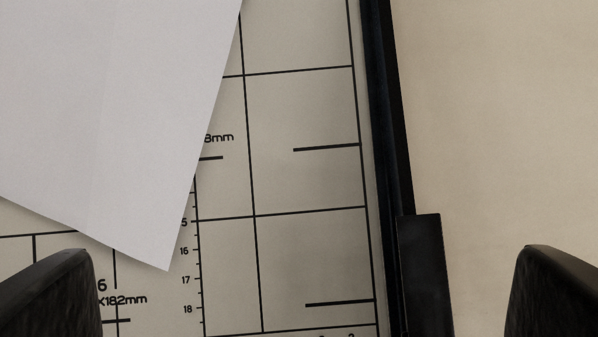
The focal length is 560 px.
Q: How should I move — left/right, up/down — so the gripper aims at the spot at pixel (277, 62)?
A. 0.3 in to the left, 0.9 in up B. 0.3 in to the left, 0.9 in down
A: A
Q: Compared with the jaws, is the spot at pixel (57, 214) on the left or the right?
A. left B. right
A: A
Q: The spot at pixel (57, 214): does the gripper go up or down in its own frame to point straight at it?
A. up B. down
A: B
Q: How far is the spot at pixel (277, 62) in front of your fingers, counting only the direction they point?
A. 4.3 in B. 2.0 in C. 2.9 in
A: A
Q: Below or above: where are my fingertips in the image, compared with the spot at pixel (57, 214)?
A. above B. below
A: B
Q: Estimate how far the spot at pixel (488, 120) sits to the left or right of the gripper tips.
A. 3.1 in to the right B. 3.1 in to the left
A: A
